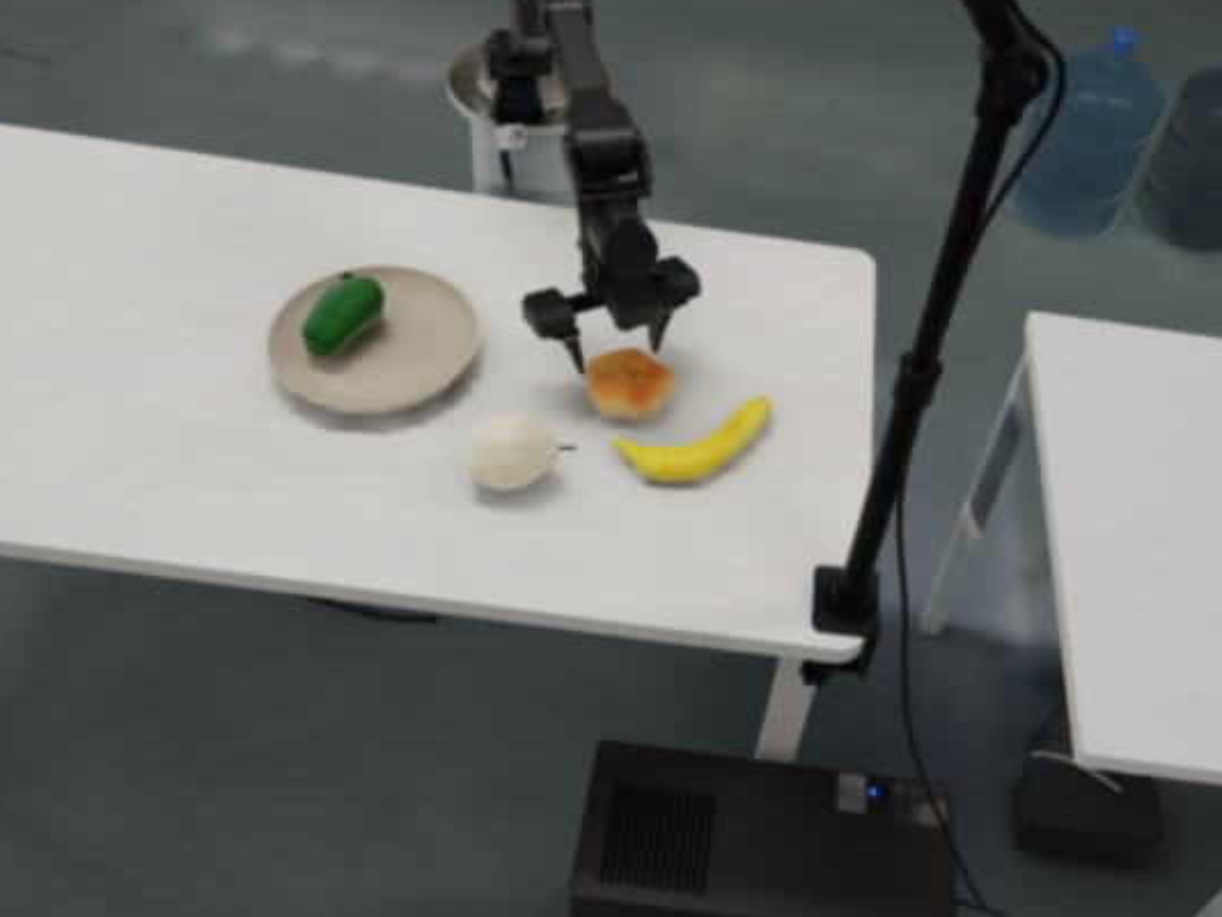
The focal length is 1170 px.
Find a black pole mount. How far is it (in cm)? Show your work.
Location: (844, 613)
Opposite edges: (812, 598), (880, 604)
Size in the image = √((880 − 812)² + (604 − 598)²) = 68 px
Actual size ≈ 6.6 cm
Distance from the camera = focal length × actual size / size in the image = 1170 × 6.6 / 68 = 113.6 cm
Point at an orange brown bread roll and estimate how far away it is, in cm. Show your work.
Location: (617, 395)
Opposite edges: (586, 383), (676, 383)
Size in the image = 676 − 586 = 90 px
Actual size ≈ 9.7 cm
Distance from the camera = focal length × actual size / size in the image = 1170 × 9.7 / 90 = 126.1 cm
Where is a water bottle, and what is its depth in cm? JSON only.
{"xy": [1220, 186], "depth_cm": 276.5}
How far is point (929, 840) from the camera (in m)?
1.332
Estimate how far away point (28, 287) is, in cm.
131.5
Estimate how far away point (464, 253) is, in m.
1.450
